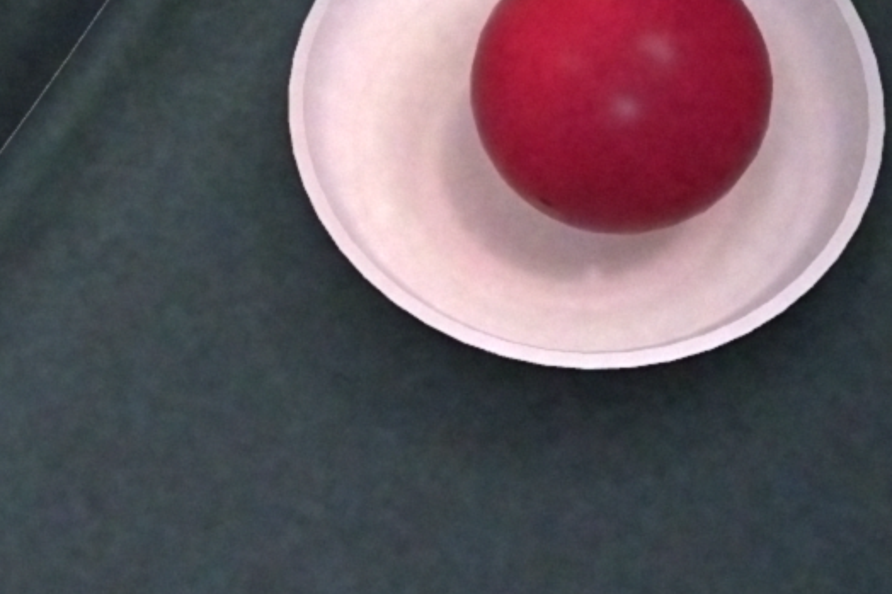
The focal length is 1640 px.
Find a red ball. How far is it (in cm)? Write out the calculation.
Pixel: (625, 106)
Opposite edges: (470, 88), (772, 88)
Size in pixels = 772 - 470 = 302 px
Real size ~ 5.0 cm
Distance from the camera = focal length * real size / size in pixels = 1640 * 5.0 / 302 = 27.2 cm
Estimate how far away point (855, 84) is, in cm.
28.2
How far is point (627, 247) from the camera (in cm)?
29.6
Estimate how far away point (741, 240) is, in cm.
29.2
